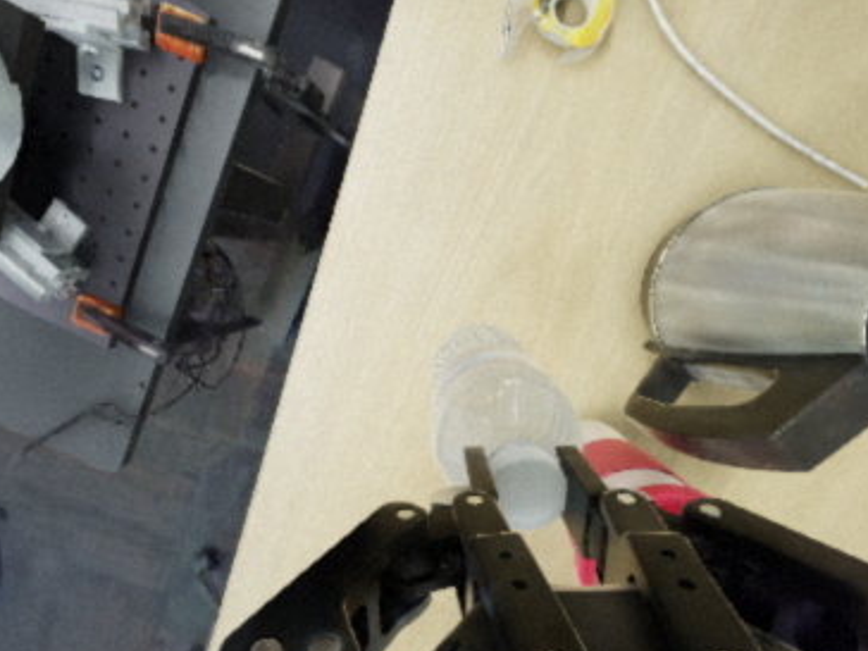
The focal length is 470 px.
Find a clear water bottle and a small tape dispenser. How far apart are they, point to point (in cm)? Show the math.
Clear water bottle: at (497, 389), depth ≈ 18.0 cm
Small tape dispenser: at (523, 8), depth ≈ 31.6 cm
Gap in the image plane ≈ 26.4 cm
Depth gap = 31.6 - 18.0 = 13.6 cm
Straight-line distance = √(gap in the image plane² + depth gap²) = √(26.4² + 13.6²) = 29.7 cm
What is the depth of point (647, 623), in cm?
8.3
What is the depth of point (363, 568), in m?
0.096
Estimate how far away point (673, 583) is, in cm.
8.3
